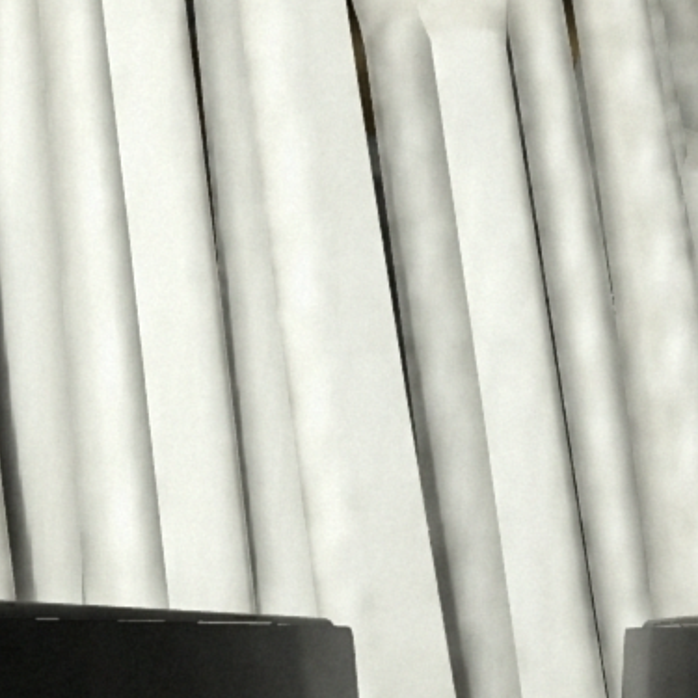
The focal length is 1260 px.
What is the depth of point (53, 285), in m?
0.200
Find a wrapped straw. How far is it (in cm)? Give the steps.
Pixel: (376, 481)
Opposite edges: (300, 483), (416, 464)
Apparent span = √((416 - 300)² + (483 - 464)²) = 118 px
Physical span ≈ 1.8 cm
Depth = focal length · physical span / apparent span = 1260 · 1.8 / 118 = 19.2 cm
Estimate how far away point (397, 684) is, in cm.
17.8
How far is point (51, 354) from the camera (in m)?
0.196
